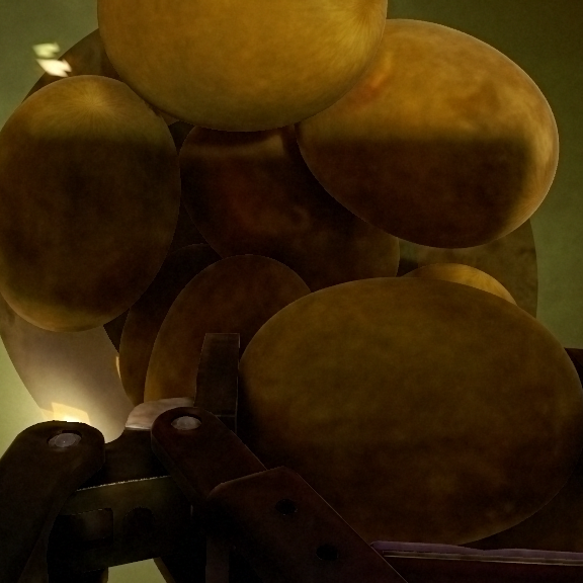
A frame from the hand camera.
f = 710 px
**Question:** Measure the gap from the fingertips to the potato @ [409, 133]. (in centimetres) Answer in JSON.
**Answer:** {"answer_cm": 5.4}

